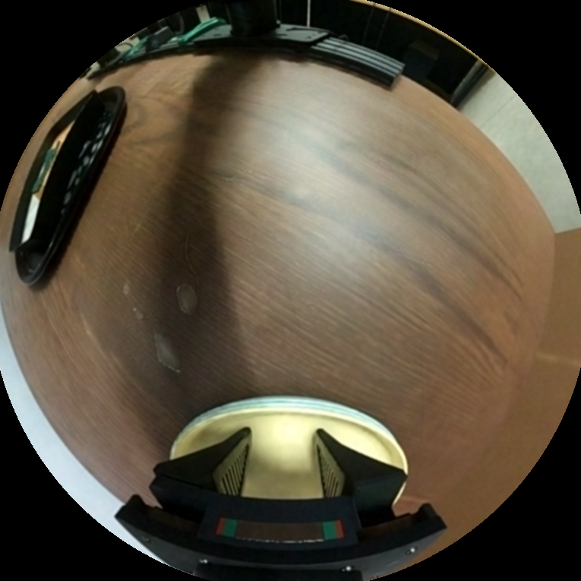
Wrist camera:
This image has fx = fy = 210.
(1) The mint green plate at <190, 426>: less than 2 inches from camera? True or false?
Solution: False.
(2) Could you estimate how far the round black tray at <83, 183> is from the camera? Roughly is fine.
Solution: About 5 inches.
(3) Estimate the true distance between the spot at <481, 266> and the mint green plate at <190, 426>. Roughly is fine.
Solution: About 10 inches.
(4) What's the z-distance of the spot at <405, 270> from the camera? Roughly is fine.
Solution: About 5 inches.
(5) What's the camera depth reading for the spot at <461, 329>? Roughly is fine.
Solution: About 5 inches.
